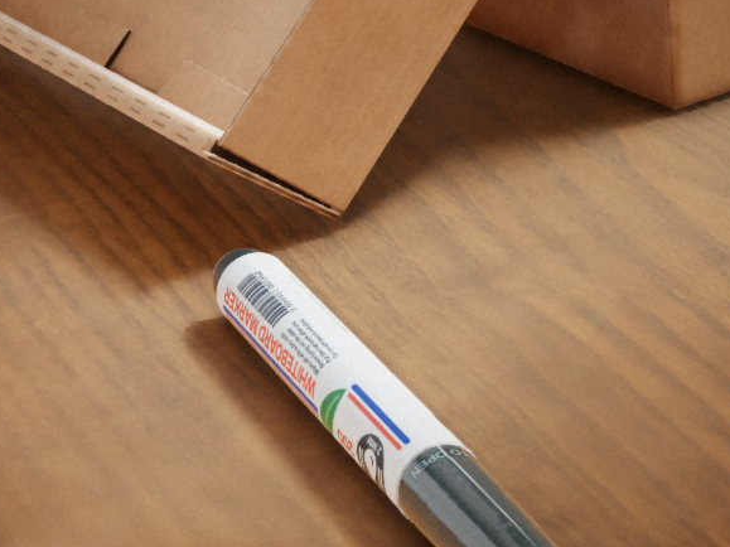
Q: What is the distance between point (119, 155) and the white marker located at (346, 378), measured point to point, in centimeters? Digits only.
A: 16.9
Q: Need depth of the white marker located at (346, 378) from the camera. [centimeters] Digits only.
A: 49.2
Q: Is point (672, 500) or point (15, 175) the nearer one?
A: point (672, 500)
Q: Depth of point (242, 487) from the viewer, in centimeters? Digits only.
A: 49.0
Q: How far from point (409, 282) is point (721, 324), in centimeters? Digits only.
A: 6.9
